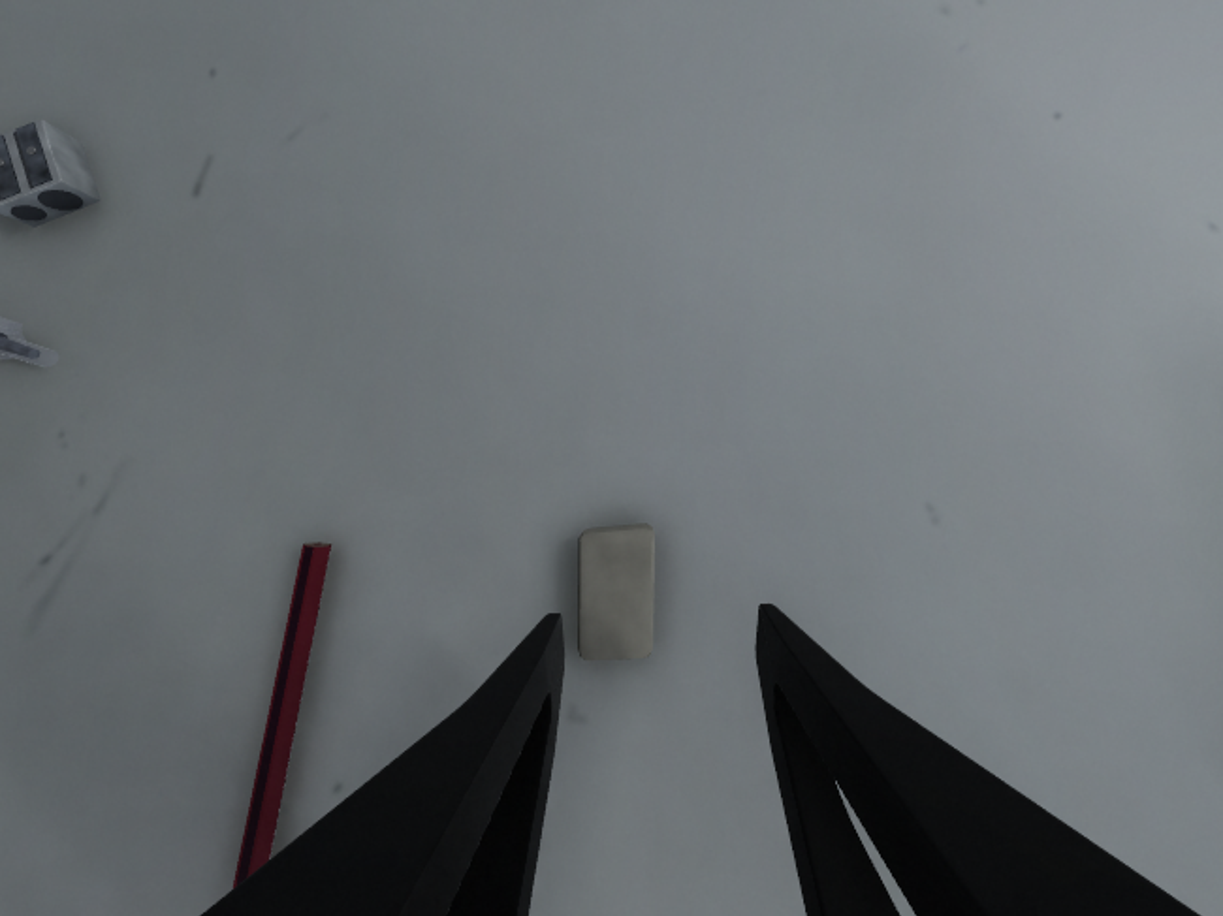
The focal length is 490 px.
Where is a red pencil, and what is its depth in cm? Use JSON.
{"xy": [301, 617], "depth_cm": 14.8}
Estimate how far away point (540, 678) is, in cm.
8.5
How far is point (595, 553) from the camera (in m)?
0.146
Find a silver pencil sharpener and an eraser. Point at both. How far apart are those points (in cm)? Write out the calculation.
Silver pencil sharpener: at (36, 187), depth ~ 16.3 cm
Eraser: at (603, 599), depth ~ 14.4 cm
Offset across the image ~ 23.0 cm
Depth offset = 16.3 - 14.4 = 1.9 cm
Total distance = sqrt(offset across the image**2 + depth offset**2) = sqrt(23.0**2 + 1.9**2) = 23.1 cm
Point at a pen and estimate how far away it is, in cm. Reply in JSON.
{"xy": [6, 339], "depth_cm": 16.0}
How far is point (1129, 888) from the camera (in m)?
0.040
